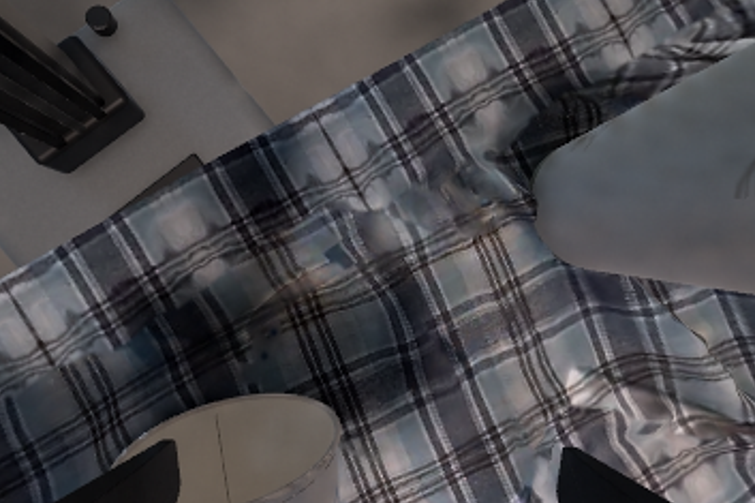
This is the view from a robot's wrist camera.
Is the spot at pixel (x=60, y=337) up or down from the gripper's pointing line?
down
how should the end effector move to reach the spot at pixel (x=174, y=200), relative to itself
0.093 metres left, 0.036 metres up, 0.129 metres forward
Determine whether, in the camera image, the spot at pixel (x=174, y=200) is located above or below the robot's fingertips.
above
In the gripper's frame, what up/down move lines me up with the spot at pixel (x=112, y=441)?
0.068 metres down
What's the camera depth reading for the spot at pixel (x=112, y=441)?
0.211 metres
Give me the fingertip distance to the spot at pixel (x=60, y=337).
0.180 metres
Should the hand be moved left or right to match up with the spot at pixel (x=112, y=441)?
left
